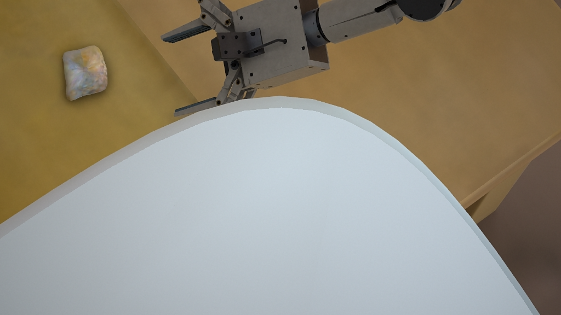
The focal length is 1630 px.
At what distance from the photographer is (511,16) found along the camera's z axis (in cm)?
189.7

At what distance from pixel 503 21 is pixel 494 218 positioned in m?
0.754

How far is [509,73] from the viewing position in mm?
1879

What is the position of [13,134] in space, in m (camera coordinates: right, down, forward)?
(-0.292, -0.026, 1.784)

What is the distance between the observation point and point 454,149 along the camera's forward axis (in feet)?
6.084

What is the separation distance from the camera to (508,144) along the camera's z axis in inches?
73.14

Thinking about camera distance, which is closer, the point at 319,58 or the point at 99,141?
the point at 319,58

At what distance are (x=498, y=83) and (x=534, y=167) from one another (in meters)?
0.770

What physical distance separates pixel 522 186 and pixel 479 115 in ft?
2.531

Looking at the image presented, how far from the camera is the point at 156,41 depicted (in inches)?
73.83

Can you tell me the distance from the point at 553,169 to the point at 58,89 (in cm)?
107.6

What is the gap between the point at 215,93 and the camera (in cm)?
186.2

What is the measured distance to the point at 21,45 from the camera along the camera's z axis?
181.0 cm

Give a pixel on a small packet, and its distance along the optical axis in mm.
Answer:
(87,80), 1785 mm

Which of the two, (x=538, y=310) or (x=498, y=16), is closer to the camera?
(x=498, y=16)

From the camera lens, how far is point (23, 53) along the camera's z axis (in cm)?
180.8

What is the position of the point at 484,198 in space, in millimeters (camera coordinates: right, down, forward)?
(290, 58, 2322)

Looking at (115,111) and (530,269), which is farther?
(530,269)
